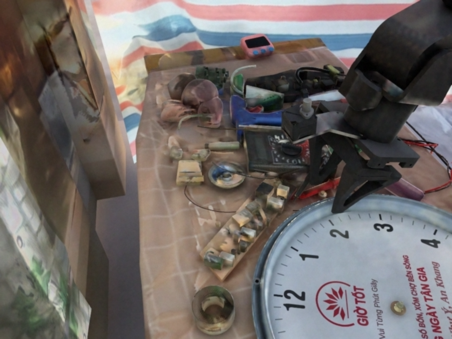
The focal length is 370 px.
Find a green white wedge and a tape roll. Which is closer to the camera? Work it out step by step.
Green white wedge: pixel (265, 99), depth ≈ 63.3 cm
Tape roll: pixel (217, 294), depth ≈ 37.5 cm
Comparison: 37.5 < 63.3
Closer: tape roll
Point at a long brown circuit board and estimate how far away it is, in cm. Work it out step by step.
Location: (246, 224)
Edges: (234, 213), (260, 235)
Span in pixels = √((260 − 234)² + (235 − 213)²) = 34 px
Actual span ≈ 4.5 cm
Distance from the camera = focal length × actual span ÷ span in pixels = 370 × 4.5 ÷ 34 = 49.0 cm
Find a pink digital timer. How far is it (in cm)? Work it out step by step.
Location: (250, 46)
Edges: (242, 49), (271, 42)
Span in pixels = √((271 − 242)² + (49 − 42)²) = 30 px
Actual span ≈ 6.4 cm
Distance from the camera = focal length × actual span ÷ span in pixels = 370 × 6.4 ÷ 30 = 78.9 cm
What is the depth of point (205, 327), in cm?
35.9
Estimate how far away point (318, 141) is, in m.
0.41
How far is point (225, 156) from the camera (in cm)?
56.4
